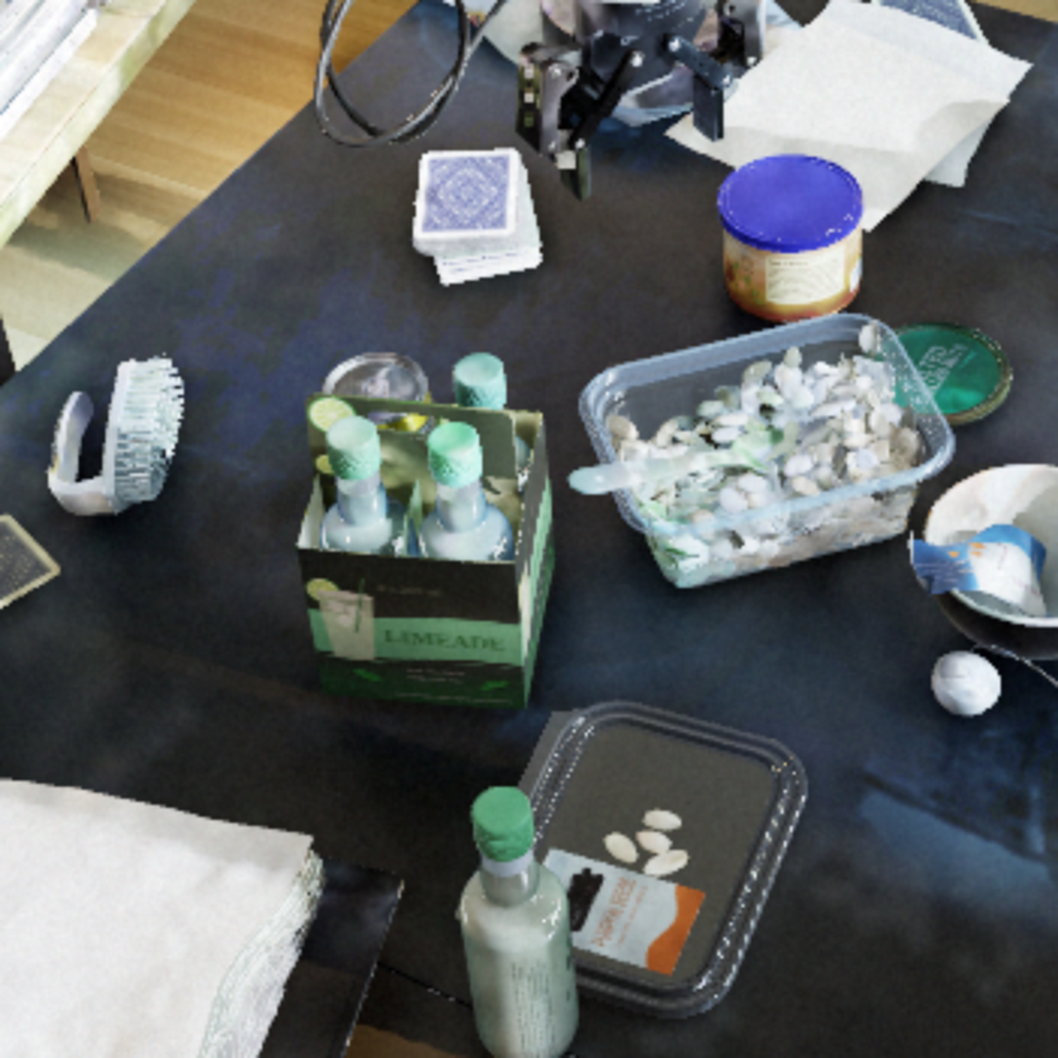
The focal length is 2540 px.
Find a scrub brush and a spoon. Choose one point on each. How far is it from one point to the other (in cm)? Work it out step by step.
Scrub brush: at (122, 471), depth ≈ 144.0 cm
Spoon: at (640, 474), depth ≈ 135.4 cm
Gap in the image plane ≈ 29.1 cm
Depth gap = 144.0 − 135.4 = 8.6 cm
Straight-line distance = √(gap in the image plane² + depth gap²) = √(29.1² + 8.6²) = 30.3 cm
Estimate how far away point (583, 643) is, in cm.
136.4
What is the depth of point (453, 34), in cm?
178.9
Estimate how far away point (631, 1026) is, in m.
1.188
